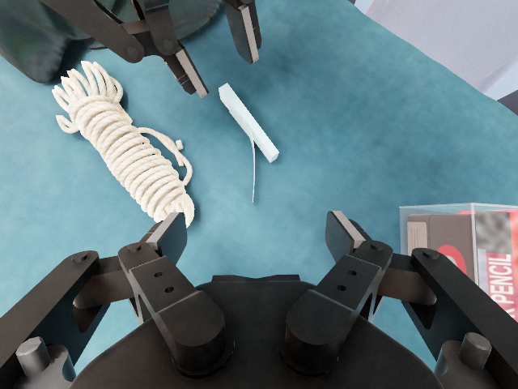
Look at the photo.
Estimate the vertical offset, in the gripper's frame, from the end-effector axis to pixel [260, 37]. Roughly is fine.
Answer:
11 cm up
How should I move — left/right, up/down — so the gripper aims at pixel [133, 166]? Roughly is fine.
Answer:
9 cm left, then 3 cm up
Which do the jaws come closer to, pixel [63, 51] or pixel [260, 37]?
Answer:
pixel [260, 37]
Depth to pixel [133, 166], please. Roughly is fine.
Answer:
around 18 cm
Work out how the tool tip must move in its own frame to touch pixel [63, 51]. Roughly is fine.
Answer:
18 cm left, then 12 cm up, then 11 cm forward
